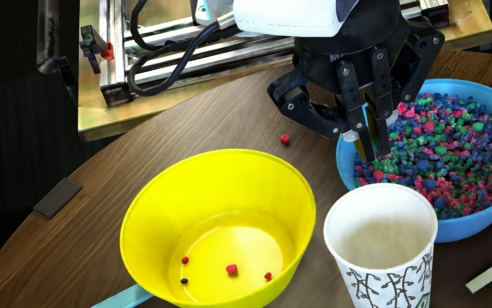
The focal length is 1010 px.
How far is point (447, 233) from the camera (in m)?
0.86
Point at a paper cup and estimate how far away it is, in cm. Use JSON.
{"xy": [399, 252], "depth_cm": 84.7}
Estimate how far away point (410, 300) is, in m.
0.79
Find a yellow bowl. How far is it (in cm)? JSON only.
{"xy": [222, 215], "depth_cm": 95.7}
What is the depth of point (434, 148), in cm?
92.2
